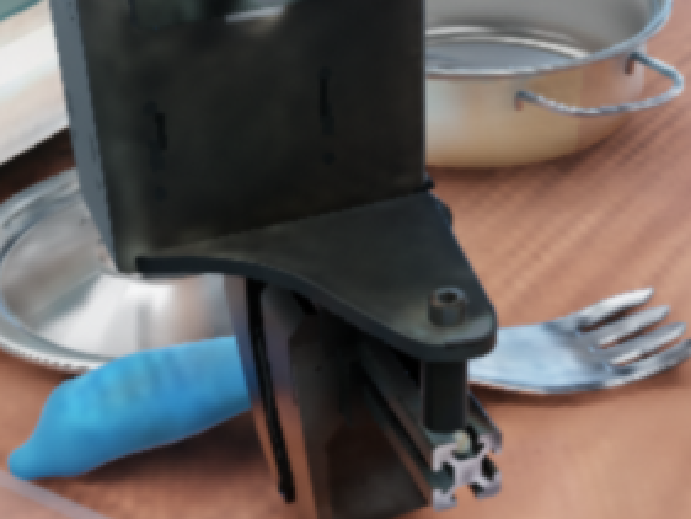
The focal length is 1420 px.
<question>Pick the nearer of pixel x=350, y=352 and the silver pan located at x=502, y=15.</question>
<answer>pixel x=350, y=352</answer>
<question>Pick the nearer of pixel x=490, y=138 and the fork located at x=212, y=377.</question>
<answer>the fork located at x=212, y=377</answer>
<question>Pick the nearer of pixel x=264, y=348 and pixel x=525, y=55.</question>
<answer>pixel x=264, y=348</answer>
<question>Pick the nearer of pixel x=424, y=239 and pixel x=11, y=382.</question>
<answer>pixel x=424, y=239</answer>
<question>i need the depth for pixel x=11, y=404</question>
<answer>approx. 0.282m</answer>
